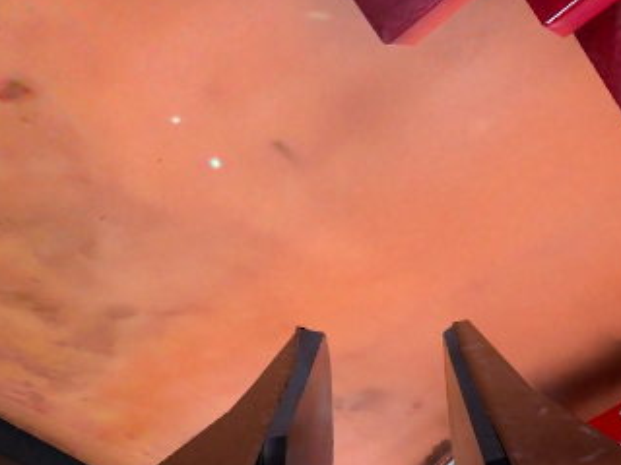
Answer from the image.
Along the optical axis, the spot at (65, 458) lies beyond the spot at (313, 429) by two hundred eighteen millimetres.
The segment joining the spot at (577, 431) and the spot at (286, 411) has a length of thirty-four millimetres.
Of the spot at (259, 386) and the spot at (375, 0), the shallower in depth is the spot at (259, 386).
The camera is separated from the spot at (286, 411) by one hundred five millimetres.
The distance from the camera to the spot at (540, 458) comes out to eighty-five millimetres.
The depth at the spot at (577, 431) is ninety-one millimetres.
